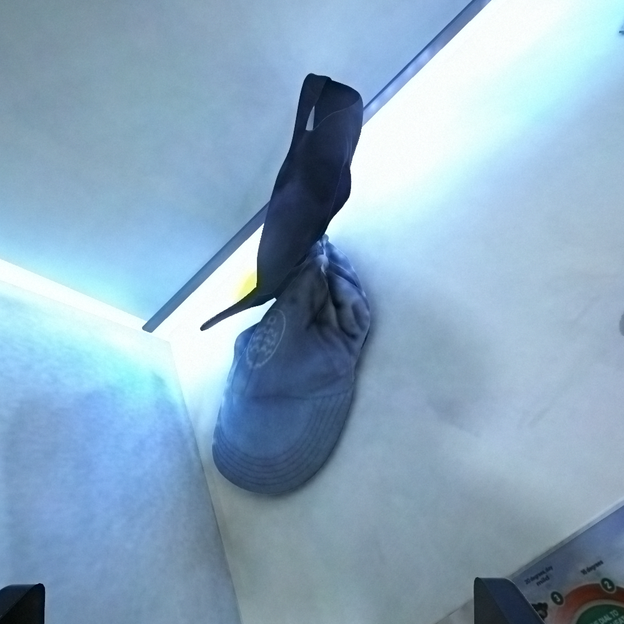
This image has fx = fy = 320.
> At what distance from the camera does the blue-grey cap located at 327,325 appear? Don't use digits.
twenty-eight centimetres
> What's the range from the camera to the dark blue cap located at 328,154? Don't use digits.
twenty-four centimetres
> Report the point-to-point distance between the blue-grey cap located at 327,325 and the dark blue cap located at 328,154. Don't use digits.
fourteen centimetres
> Where along the depth axis is the spot at 105,359, counting from the camera? Don't use digits.
thirty-six centimetres
> What distance separates the spot at 545,303 from the spot at 111,573? Don't use digits.
thirty-seven centimetres
